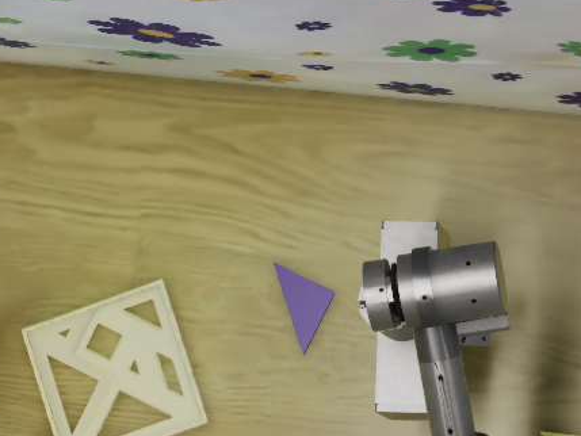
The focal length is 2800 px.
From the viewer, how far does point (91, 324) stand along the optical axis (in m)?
2.37

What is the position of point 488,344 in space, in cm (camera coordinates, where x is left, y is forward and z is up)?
(-15.7, 221.5, -10.0)

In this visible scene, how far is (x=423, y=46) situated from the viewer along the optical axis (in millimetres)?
2126

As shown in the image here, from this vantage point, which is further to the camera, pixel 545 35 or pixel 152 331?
pixel 152 331

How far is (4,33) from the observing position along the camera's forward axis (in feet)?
7.26

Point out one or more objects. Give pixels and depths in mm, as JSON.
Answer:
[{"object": "purple medium triangle", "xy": [309, 295], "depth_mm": 2342}]

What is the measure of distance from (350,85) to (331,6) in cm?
32.3

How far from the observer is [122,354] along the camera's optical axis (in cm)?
236.5

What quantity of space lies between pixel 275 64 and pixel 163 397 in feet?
1.02

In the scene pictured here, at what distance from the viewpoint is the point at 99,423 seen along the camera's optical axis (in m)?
2.36

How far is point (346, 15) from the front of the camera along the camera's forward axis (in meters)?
2.02

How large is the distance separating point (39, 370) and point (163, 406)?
0.11 metres

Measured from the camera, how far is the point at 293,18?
6.659 feet

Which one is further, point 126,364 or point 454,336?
point 126,364

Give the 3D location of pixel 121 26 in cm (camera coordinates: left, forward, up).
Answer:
(12.8, 212.1, 14.5)

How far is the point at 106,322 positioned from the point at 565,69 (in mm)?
469

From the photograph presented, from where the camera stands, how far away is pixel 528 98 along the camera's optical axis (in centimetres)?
228.1
